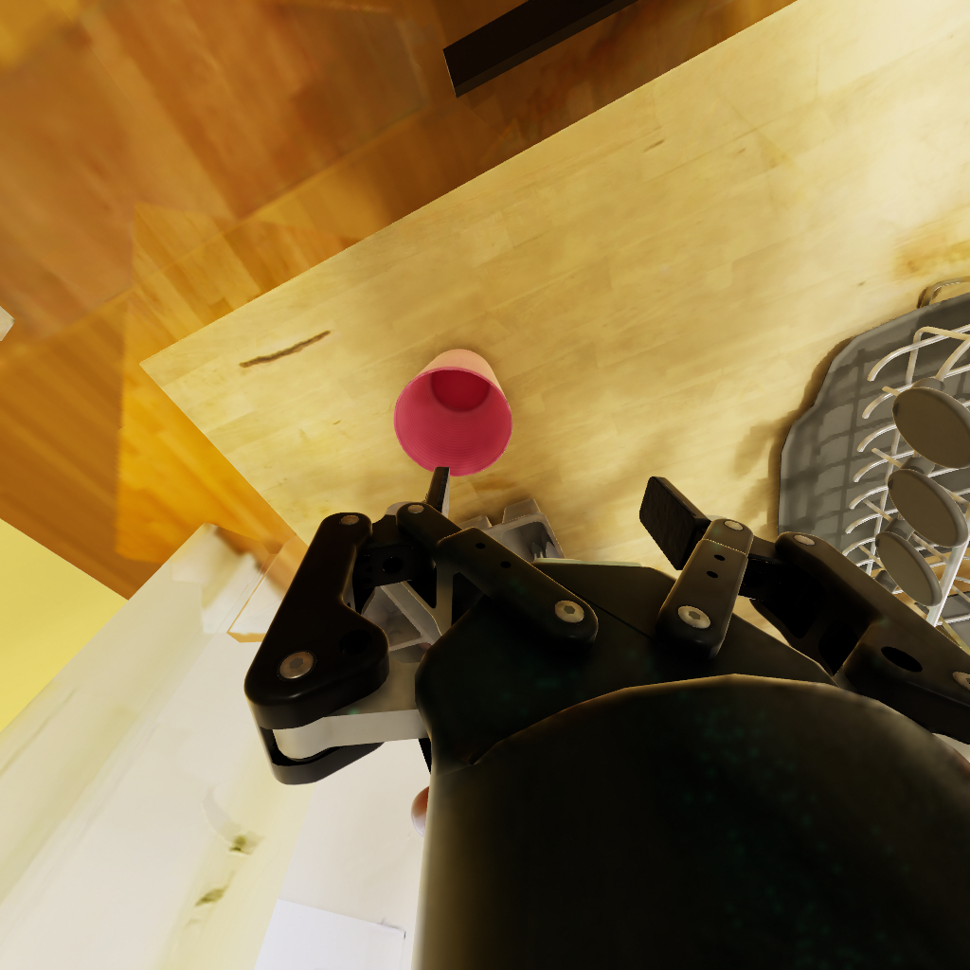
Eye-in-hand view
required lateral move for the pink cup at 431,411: left
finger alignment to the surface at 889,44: right by 0.196 m and up by 0.199 m
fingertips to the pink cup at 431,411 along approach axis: 0.140 m
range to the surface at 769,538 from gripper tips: 0.370 m
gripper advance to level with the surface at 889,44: 0.130 m
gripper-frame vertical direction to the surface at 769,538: down
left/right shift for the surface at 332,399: left by 0.156 m
